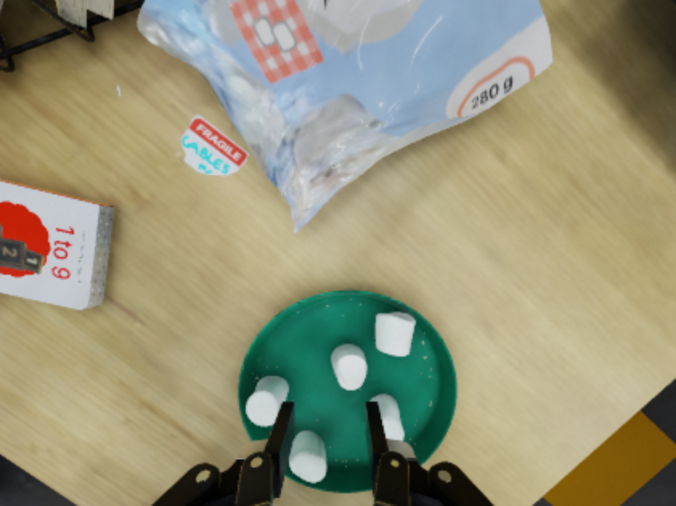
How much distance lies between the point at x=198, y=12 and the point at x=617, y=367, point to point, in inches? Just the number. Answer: 16.5
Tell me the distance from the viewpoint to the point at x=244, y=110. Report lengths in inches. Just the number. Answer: 6.4
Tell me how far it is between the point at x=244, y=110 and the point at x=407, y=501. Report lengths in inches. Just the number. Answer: 8.4
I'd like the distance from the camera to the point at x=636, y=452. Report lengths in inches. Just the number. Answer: 40.5
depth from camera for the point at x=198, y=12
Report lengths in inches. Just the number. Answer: 5.2
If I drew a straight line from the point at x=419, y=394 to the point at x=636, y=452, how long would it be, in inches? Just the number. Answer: 68.0
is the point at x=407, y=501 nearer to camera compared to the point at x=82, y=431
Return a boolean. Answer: true
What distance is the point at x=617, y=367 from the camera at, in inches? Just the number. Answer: 8.5
